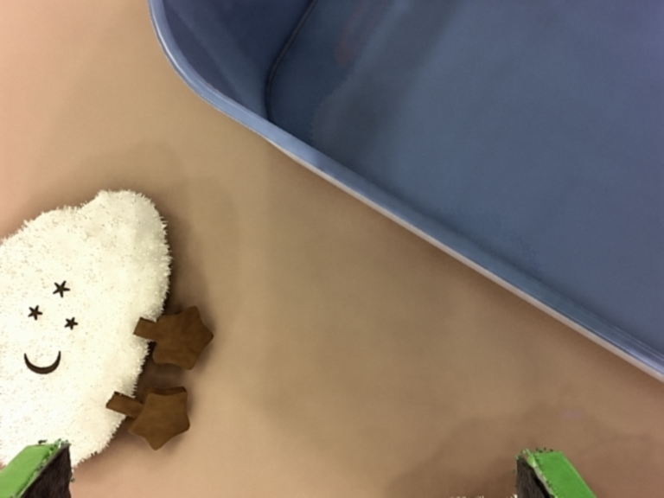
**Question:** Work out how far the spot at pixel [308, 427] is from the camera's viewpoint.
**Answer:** 238 mm.

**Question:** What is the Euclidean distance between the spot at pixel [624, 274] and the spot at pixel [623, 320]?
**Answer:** 15 mm.

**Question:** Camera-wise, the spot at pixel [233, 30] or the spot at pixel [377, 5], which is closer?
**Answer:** The spot at pixel [233, 30].

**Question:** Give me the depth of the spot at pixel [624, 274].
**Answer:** 218 mm.

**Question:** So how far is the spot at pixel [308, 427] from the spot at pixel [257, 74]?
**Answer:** 127 mm.

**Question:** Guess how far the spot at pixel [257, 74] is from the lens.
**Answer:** 231 mm.

